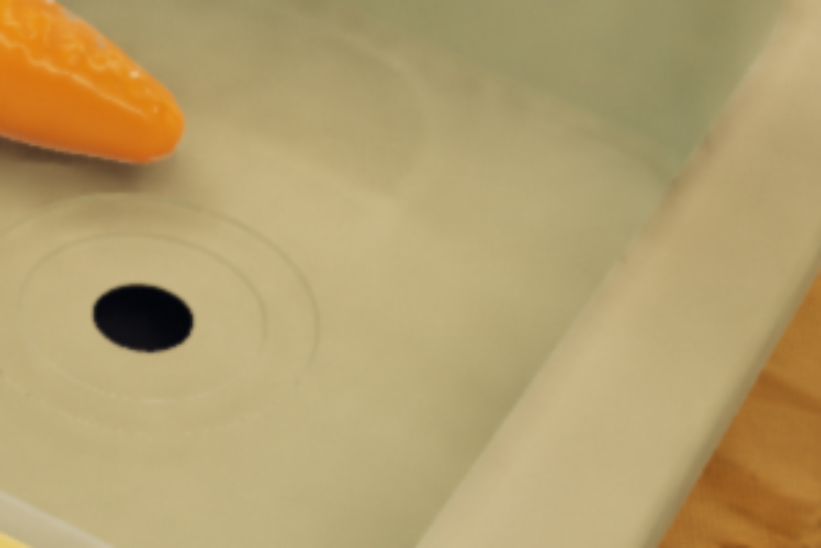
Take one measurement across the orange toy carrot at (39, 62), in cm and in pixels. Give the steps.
Actual size ≈ 2.6 cm
Opposite edges: (2, 137), (65, 11)
Size in the image = √((65 − 2)² + (137 − 11)²) = 141 px
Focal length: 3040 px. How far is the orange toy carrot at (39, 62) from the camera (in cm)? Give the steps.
Distance from the camera = focal length × actual size / size in the image = 3040 × 2.6 / 141 = 56.1 cm
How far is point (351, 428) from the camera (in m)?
0.532
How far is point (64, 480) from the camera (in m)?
0.511
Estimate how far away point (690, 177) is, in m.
0.510
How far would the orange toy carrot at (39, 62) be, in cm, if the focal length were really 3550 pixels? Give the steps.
Distance from the camera = focal length × actual size / size in the image = 3550 × 2.6 / 141 = 65.5 cm
